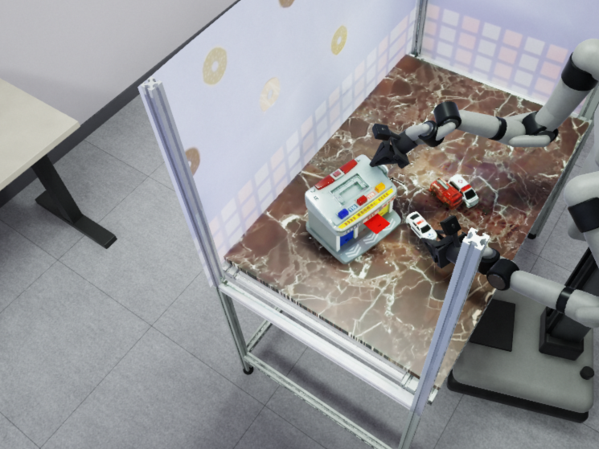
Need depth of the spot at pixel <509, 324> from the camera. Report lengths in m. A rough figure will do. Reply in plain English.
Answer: 2.1 m.
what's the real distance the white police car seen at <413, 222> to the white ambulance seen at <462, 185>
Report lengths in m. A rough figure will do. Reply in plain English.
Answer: It's about 0.2 m.
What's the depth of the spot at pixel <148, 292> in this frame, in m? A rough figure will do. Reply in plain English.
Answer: That's 2.5 m.
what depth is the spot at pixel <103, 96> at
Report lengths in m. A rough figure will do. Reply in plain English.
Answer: 3.1 m or so.
